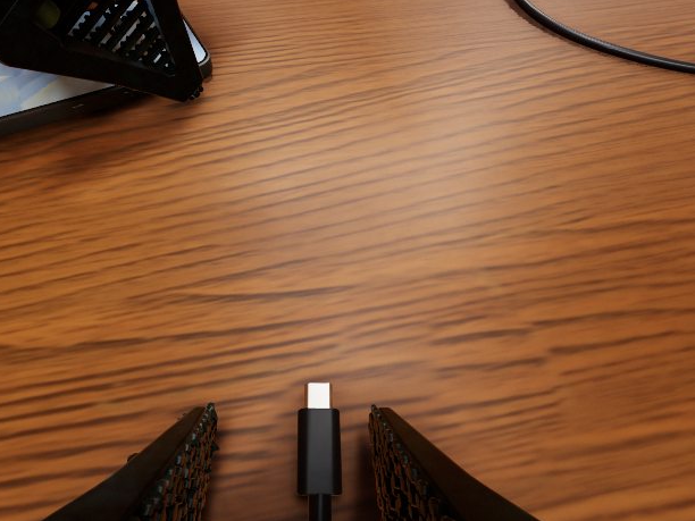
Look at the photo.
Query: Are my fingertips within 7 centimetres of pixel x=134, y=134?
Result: No.
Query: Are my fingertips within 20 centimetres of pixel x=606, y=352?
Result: Yes.
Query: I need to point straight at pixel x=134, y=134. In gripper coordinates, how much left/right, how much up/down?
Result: 7.0 centimetres to the left, then 6.4 centimetres up.
